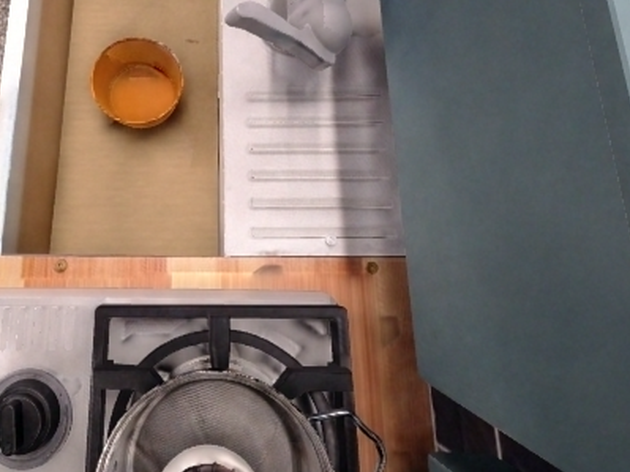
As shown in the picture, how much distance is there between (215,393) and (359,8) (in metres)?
0.260

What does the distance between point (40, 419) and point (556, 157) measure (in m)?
0.229

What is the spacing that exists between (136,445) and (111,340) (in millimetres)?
53

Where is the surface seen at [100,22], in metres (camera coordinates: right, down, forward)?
(-0.208, -0.206, 0.296)

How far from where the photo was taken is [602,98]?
9.9 centimetres

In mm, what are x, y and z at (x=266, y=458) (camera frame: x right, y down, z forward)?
(-30, 104, 189)

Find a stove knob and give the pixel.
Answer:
[22,425]

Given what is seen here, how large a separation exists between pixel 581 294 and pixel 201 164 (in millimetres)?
271

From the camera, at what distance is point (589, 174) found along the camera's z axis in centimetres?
10.7

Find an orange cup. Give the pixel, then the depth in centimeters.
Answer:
(138, 89), 30.1 centimeters

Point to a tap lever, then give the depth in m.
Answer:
[311,27], 0.193 m

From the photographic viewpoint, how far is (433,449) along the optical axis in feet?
0.812

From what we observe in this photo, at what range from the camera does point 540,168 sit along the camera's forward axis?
12.0cm

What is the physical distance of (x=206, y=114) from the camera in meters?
0.322

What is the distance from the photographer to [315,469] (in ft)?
0.593

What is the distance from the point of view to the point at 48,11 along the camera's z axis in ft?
0.793

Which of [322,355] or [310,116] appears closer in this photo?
[322,355]

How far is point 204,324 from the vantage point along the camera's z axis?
0.672 ft
